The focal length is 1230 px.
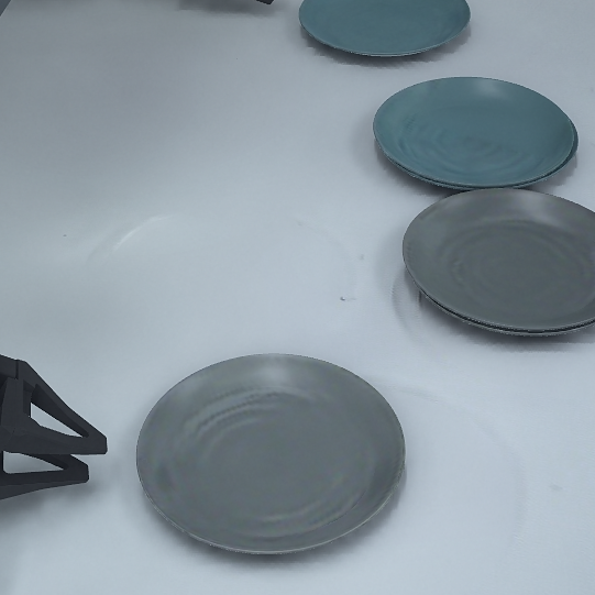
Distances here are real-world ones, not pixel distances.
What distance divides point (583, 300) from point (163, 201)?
0.377m

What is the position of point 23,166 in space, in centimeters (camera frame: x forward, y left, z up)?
(114.0, 25.4, 12.1)

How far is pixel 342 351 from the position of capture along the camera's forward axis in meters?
0.937

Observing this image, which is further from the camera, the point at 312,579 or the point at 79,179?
the point at 79,179

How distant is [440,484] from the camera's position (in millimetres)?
833

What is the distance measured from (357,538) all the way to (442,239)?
1.034ft

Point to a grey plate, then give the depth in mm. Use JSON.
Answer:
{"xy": [244, 448], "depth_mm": 855}

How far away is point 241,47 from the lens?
130.8cm

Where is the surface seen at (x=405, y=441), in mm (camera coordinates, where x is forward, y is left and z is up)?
(864, -76, -101)

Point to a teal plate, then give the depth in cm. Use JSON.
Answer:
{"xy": [465, 118], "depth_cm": 117.3}

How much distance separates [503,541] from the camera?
0.794 m

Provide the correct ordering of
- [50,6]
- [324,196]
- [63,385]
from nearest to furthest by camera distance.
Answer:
[63,385]
[324,196]
[50,6]

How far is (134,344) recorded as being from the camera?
0.946 meters

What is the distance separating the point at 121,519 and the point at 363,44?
665mm

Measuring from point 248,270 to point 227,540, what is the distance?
295 millimetres

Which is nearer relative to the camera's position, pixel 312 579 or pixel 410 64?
pixel 312 579

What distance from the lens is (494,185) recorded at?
3.478ft

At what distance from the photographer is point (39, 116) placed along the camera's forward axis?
3.965 ft

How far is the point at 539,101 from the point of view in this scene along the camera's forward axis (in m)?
1.172
